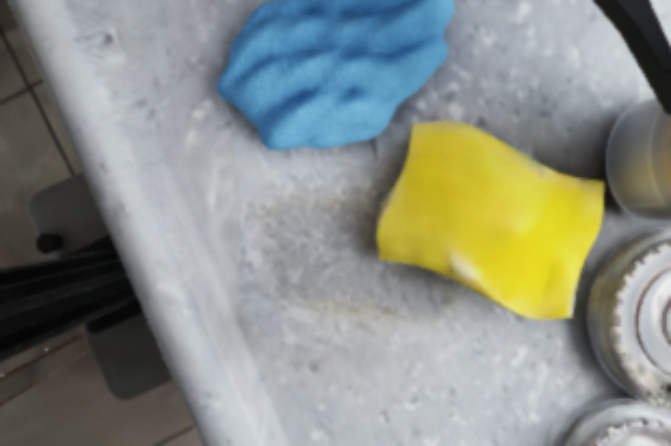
Prompt: What's the physical length of the yellow sponge at (449, 224)?
A) 10.2 cm B) 18.1 cm C) 32.1 cm D) 5.8 cm
Response: A)

Prompt: Verify: width of the yellow sponge at (449, 224) > 20 cm?
A) No B) Yes
Response: A)

